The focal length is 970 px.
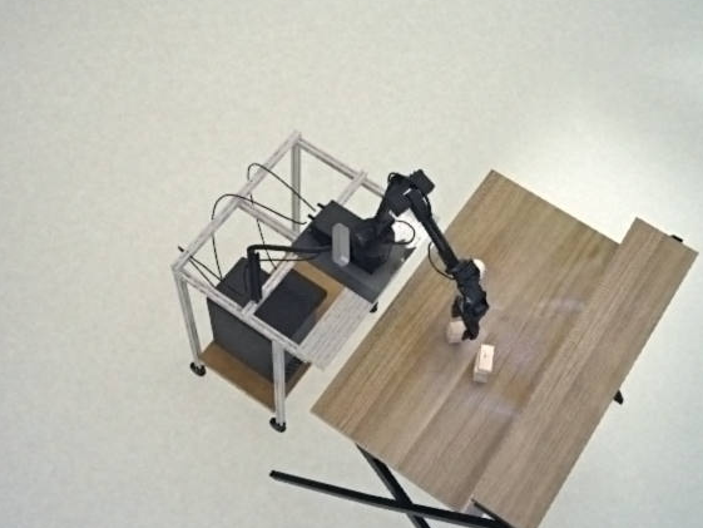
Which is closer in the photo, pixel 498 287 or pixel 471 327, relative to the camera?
pixel 471 327

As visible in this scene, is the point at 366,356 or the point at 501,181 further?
the point at 501,181

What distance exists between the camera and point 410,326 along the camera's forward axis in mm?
2266

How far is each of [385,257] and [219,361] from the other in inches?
28.73

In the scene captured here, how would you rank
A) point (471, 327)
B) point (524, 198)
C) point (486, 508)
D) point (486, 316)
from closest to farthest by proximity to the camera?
1. point (486, 508)
2. point (471, 327)
3. point (486, 316)
4. point (524, 198)

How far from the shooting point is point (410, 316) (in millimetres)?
2278

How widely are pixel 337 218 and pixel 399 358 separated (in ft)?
1.20

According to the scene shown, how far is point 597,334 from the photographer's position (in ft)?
7.00

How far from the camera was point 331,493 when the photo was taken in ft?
8.28

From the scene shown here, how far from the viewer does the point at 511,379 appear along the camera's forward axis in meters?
2.22

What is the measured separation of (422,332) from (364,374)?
174 millimetres

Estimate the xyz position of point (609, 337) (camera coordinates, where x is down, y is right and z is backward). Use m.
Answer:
(0.164, 0.571, -2.129)

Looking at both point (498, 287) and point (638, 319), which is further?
point (498, 287)

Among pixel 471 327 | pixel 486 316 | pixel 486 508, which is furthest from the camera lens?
pixel 486 316

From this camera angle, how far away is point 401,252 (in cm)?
235.4

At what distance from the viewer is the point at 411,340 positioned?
2249mm

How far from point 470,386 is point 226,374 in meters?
0.85

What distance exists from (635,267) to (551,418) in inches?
17.02

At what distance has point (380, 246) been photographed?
2253 mm

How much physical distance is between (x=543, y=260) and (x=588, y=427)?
488 mm

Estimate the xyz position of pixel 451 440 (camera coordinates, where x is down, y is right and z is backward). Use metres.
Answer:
(0.391, 0.222, -2.141)

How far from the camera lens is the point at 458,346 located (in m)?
2.25

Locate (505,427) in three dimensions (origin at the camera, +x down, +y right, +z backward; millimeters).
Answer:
(365, 345, -2162)
